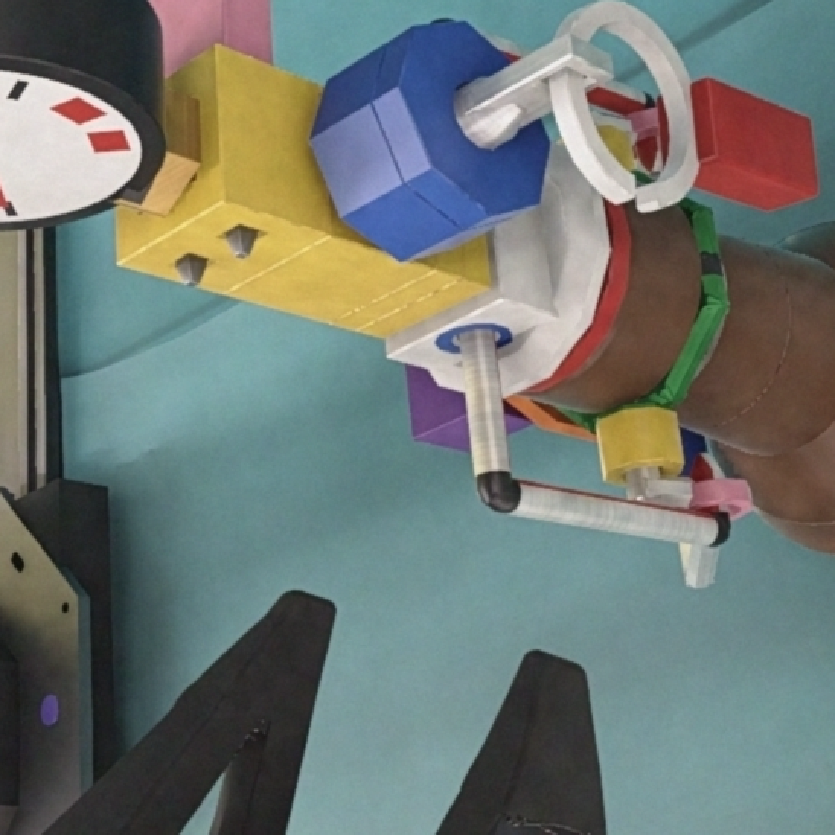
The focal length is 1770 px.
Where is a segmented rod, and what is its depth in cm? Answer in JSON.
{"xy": [639, 518], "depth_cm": 30.6}
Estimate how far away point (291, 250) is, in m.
0.27
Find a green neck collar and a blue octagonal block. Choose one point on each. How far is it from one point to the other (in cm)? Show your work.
Green neck collar: pixel (616, 431), depth ≈ 31.6 cm
Blue octagonal block: pixel (447, 200), depth ≈ 25.4 cm
Offset in the image plane ≈ 4.7 cm
Depth offset = 31.6 - 25.4 = 6.2 cm
Distance = √(offset in the image plane² + depth offset²) = √(4.7² + 6.2²) = 7.8 cm
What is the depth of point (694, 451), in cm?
38.2
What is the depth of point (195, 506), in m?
0.66
